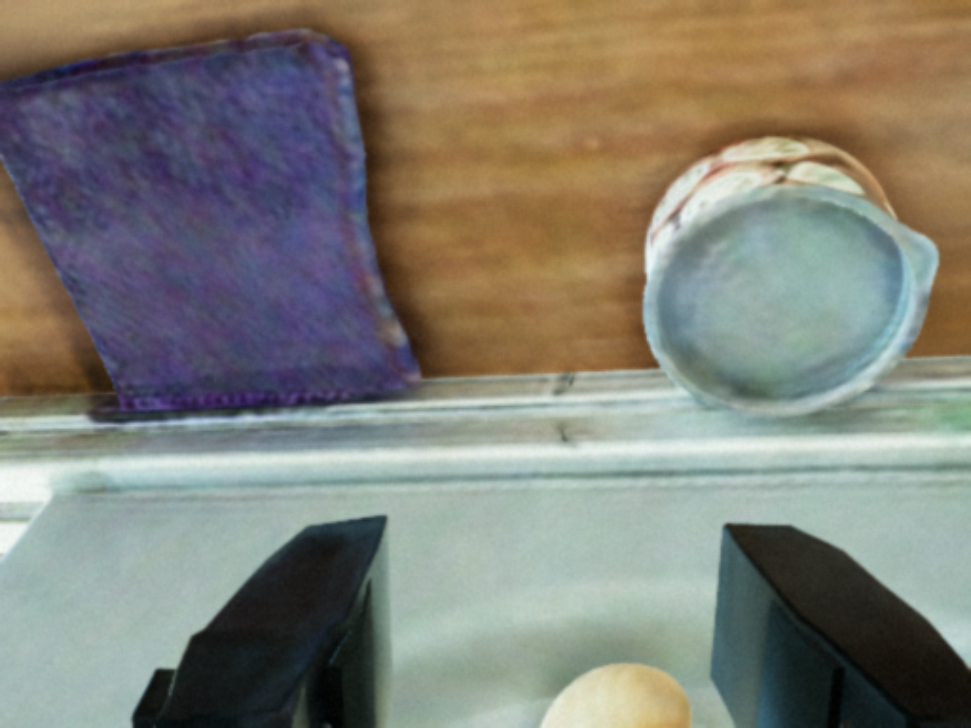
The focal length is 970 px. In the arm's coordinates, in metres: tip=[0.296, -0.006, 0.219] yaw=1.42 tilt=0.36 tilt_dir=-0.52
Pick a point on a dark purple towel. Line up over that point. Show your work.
Dark purple towel: at (258, 205)
Going straight down, the gripper lands at: (599, 178)
Gap right in the image ≈ -0.092 m
Gap up in the image ≈ -0.009 m
Image right, in the arm's axes = (cos(yaw), sin(yaw)) = (cos(1.42), sin(1.42)) = (0.150, 0.989)
Image up, in the arm's axes = (-sin(yaw), cos(yaw)) = (-0.989, 0.150)
Move = gap right × image right + gap up × image up = -0.092 × (0.150, 0.989) + (-0.009) × (-0.989, 0.150) = (-0.005, -0.092) m
Target = tip + move = (0.296, -0.006) + (-0.005, -0.092) = (0.291, -0.098) m
Distance to move = √((-0.005)² + (-0.092)²) = 0.092 m
Lined up already (within 0.02 m)? 0.092 ≥ 0.02, so no
